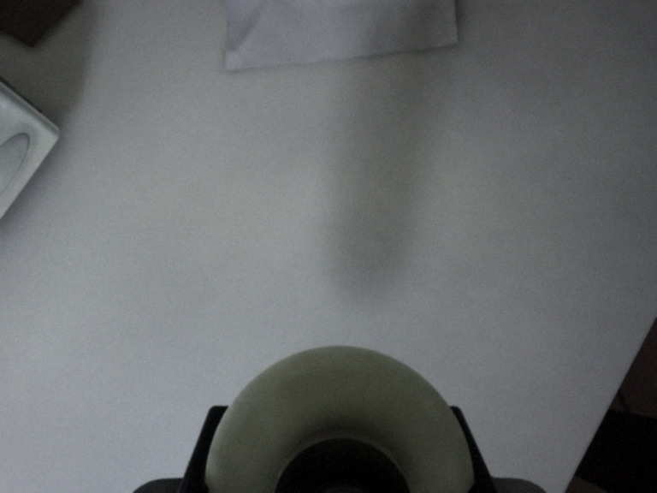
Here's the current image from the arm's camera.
* **the surface at column 384, row 436 depth estimate:** 10.9 centimeters
* **the surface at column 261, row 118 depth:** 37.3 centimeters
* **the surface at column 120, row 299 to the surface at column 261, row 118 dist:** 16.4 centimeters
* **the surface at column 120, row 299 depth:** 34.6 centimeters
* **the surface at column 137, row 306 camera range:** 34.5 centimeters
* **the surface at column 89, row 262 z distance from camera:** 35.2 centimeters
